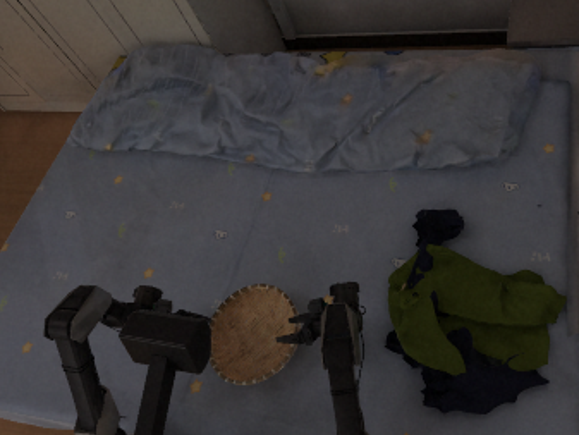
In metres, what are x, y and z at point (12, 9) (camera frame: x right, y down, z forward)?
(-1.149, -0.889, 2.644)

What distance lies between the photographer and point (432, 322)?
1.417 m

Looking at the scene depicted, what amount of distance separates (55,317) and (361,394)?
746 mm

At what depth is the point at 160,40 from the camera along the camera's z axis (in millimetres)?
2517

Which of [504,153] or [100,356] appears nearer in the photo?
[504,153]

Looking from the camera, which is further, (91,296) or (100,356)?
(100,356)

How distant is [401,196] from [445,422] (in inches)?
27.09

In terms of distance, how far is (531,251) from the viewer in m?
1.537

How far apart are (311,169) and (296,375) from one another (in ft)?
2.238

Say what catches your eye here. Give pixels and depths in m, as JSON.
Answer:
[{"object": "light blue patterned quilt", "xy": [265, 126], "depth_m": 2.113}, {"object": "green garment", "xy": [516, 317], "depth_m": 1.433}, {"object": "dark blue garment", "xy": [488, 380], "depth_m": 1.370}]

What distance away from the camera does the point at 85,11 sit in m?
2.511

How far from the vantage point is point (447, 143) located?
5.838 feet

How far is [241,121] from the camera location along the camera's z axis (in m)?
2.121

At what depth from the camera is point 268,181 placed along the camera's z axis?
1.989 m

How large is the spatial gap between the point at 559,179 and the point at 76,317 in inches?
52.39

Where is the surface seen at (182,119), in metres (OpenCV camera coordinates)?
(-0.382, -0.368, 2.229)

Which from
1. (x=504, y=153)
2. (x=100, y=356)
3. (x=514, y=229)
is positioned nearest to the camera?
(x=514, y=229)

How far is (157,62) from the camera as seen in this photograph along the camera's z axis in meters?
2.472
